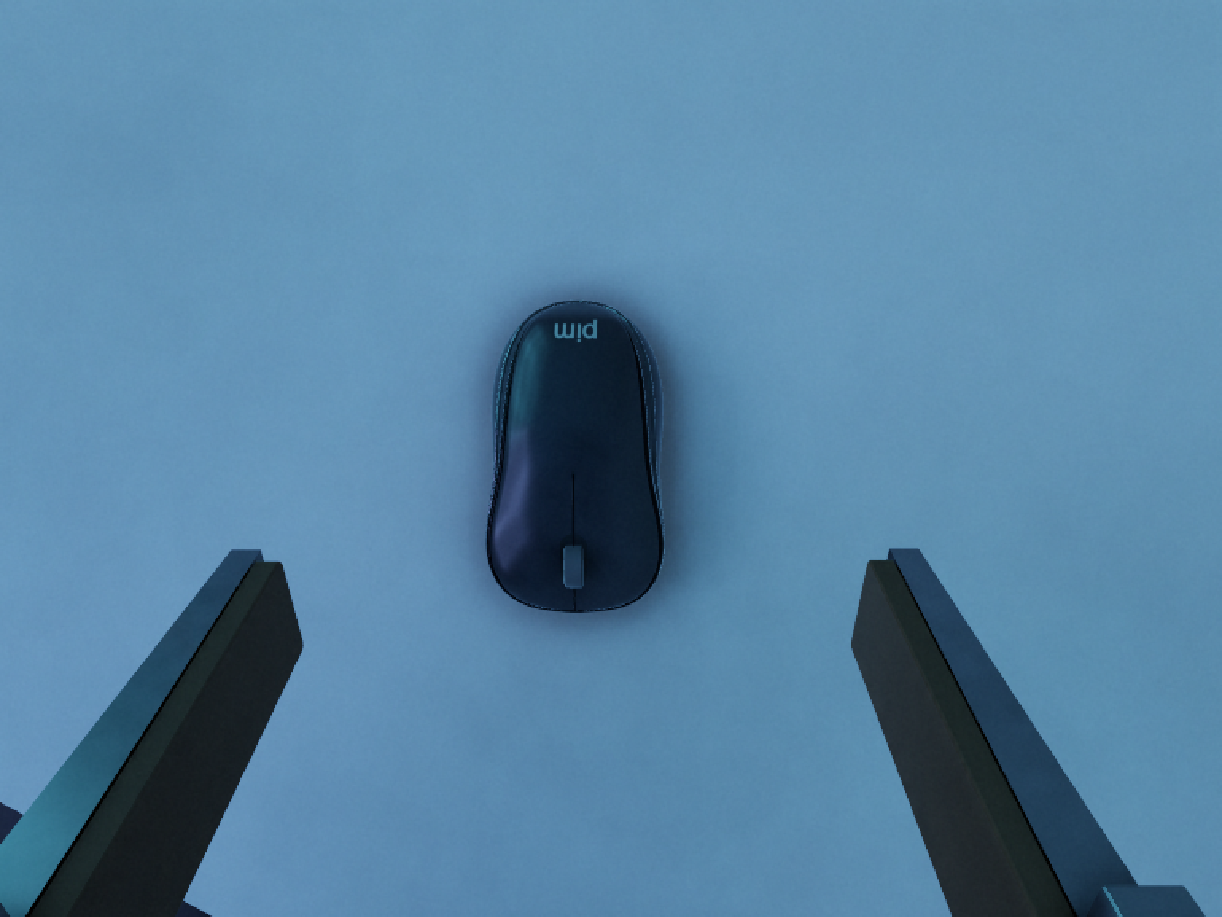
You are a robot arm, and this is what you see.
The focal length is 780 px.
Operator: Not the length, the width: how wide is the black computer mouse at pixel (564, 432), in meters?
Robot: My estimate is 0.052 meters.
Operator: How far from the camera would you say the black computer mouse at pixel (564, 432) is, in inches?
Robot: Somewhere near 9.2 inches.
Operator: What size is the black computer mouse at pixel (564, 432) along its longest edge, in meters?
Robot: 0.100 meters, roughly.
